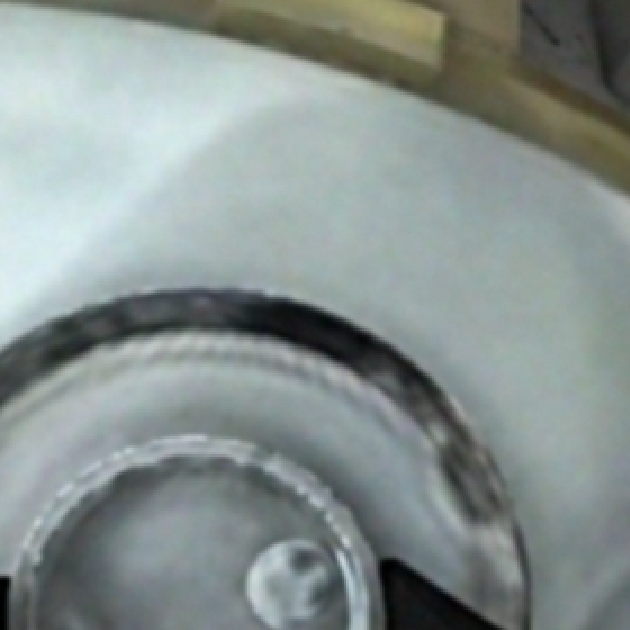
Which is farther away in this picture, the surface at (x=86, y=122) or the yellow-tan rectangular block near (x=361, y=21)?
yellow-tan rectangular block near (x=361, y=21)

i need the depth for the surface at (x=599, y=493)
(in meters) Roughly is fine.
0.14

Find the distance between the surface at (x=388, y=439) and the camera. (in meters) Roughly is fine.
0.13

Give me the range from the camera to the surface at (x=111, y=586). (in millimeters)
103

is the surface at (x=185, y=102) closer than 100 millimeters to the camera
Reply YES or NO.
NO

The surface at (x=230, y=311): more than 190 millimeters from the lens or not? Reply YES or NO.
NO

